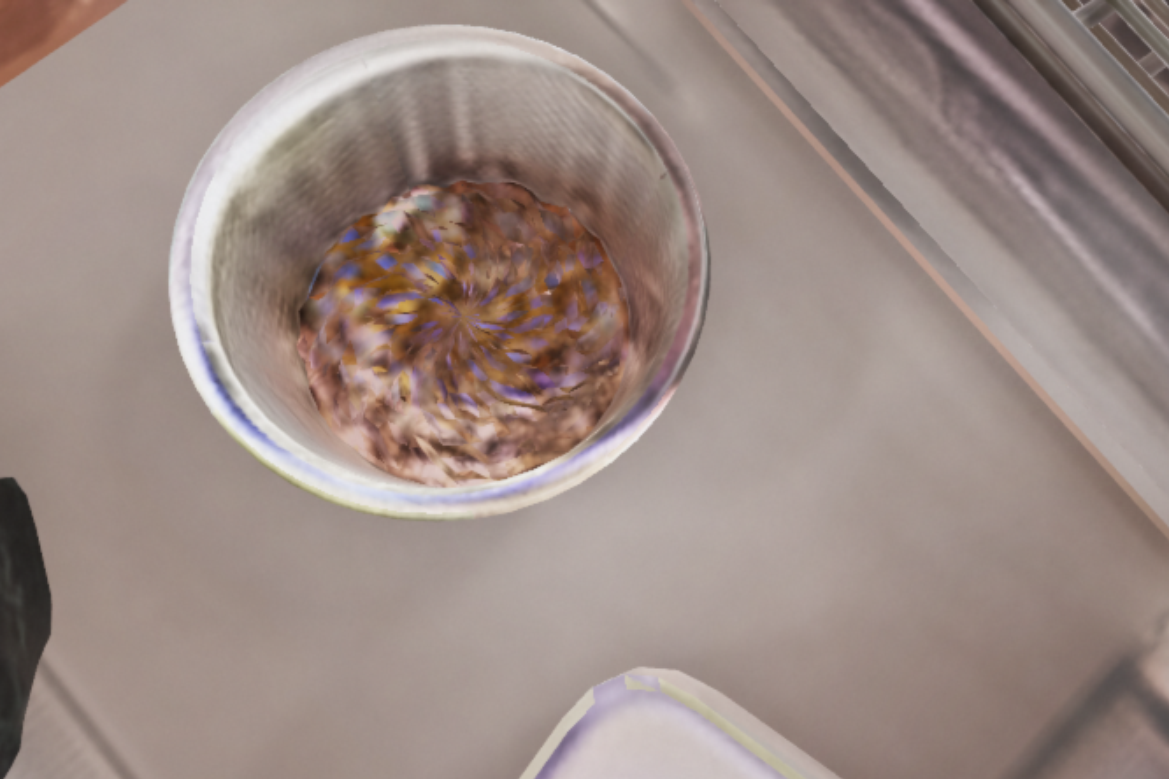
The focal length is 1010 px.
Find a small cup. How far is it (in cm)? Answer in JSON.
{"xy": [360, 104], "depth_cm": 16.9}
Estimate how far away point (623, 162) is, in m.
0.169
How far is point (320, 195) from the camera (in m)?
0.178
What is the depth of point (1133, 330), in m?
0.200
